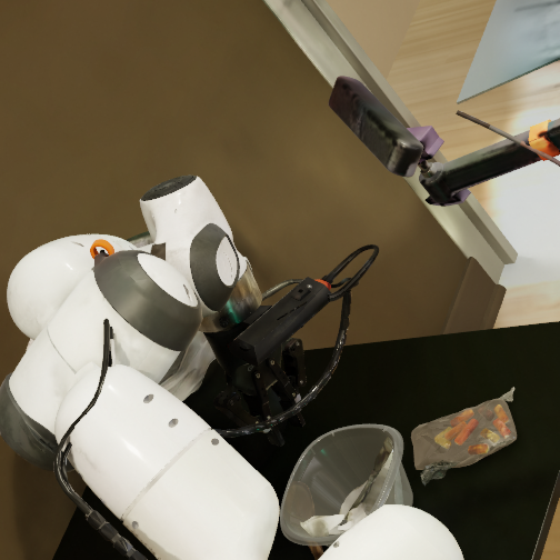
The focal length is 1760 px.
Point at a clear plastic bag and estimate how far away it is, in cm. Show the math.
Location: (497, 425)
Edges: (414, 458), (512, 416)
Size in pixels = √((512 - 414)² + (458 - 416)²) = 107 px
True size ≈ 13.4 cm
Depth = focal length × true size / size in pixels = 1760 × 13.4 / 107 = 220.4 cm
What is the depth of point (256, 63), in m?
2.951
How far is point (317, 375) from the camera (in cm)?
242.1
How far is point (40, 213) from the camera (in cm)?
256.5
